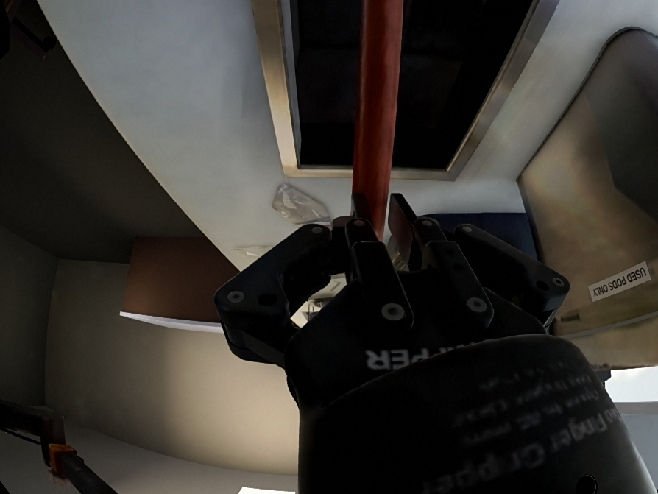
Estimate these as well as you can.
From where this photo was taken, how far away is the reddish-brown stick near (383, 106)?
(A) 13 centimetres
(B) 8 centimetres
A
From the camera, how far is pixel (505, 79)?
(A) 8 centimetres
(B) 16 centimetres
B
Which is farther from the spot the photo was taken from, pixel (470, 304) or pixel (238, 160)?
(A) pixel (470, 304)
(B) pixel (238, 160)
B
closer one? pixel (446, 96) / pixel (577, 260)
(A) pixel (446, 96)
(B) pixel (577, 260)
B
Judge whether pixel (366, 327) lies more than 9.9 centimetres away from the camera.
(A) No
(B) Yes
A
